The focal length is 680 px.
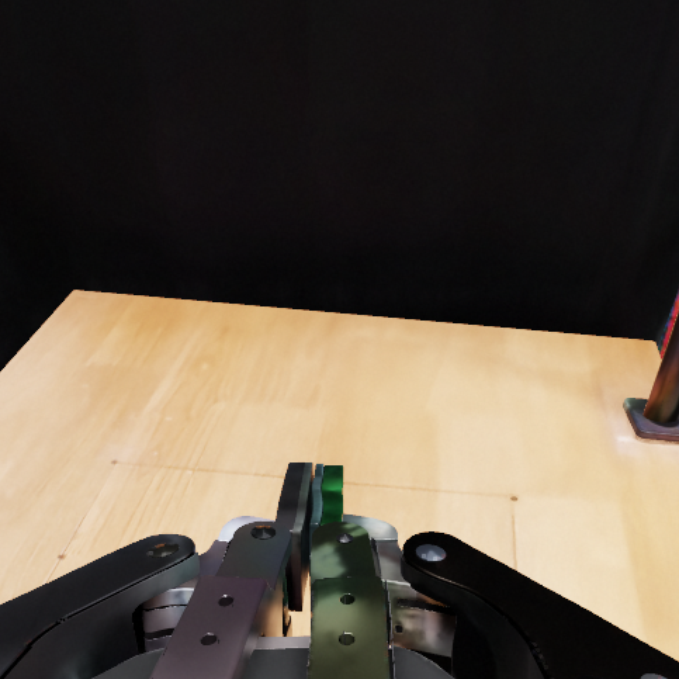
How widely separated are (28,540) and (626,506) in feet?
1.386

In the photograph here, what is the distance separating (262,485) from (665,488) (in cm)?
30.2

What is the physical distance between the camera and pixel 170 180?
2.288 ft

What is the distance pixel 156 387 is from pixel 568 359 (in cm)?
37.5

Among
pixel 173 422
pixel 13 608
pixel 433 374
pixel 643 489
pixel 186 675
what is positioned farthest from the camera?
pixel 433 374

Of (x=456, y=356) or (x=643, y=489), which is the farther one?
(x=456, y=356)

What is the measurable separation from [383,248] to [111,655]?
2.148 ft

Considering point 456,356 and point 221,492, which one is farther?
point 456,356

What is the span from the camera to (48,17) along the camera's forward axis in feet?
2.073

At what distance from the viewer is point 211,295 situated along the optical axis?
76.9 cm

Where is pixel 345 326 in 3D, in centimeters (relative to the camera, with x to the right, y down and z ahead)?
(0.6, -1.2, 67.5)

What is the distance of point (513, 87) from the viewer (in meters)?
0.661

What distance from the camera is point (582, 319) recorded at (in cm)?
84.4

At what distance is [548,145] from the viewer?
2.296 feet

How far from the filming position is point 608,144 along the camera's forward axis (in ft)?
2.306

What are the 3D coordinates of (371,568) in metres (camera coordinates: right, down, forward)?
(0.006, 0.043, 0.129)

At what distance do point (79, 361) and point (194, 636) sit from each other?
1.880 ft

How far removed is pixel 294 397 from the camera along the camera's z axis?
59.2 centimetres

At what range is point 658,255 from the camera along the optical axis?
78.9 cm

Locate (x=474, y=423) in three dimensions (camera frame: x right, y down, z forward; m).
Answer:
(0.112, 0.070, 0.562)

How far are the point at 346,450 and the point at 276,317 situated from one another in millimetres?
199

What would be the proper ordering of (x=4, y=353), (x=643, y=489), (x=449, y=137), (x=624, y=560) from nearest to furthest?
(x=624, y=560), (x=643, y=489), (x=449, y=137), (x=4, y=353)

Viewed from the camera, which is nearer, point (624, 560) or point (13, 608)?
point (13, 608)
